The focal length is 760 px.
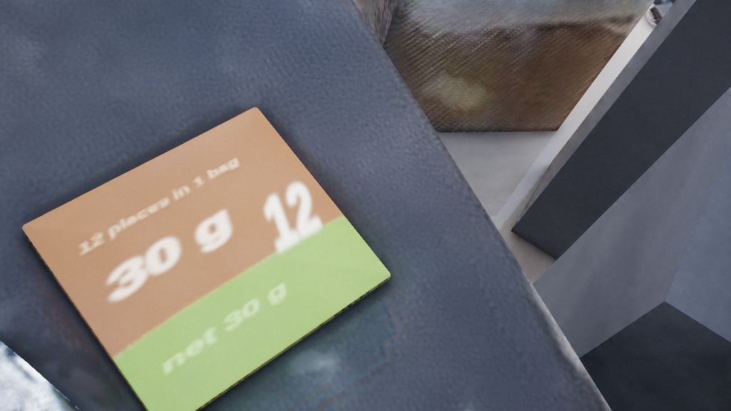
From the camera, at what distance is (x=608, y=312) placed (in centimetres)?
30.8

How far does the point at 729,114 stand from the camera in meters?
0.317

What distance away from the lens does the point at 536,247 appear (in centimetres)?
106.0

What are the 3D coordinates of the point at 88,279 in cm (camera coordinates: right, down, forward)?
(-7.7, 2.1, 21.3)

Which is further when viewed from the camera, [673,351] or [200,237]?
[673,351]

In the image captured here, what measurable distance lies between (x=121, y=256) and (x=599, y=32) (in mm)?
860

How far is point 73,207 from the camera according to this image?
222 millimetres

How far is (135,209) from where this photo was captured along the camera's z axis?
0.224 metres

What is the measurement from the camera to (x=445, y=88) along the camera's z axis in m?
1.022

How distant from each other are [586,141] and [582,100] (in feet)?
1.209

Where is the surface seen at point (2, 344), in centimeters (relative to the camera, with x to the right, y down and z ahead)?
(-9.5, 3.6, 20.0)

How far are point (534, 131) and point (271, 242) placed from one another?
0.977 metres

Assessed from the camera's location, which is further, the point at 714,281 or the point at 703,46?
the point at 703,46

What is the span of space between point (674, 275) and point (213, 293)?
6.00 inches

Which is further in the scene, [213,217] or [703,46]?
[703,46]

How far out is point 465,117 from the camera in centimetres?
109.2

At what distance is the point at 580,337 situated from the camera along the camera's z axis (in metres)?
0.328
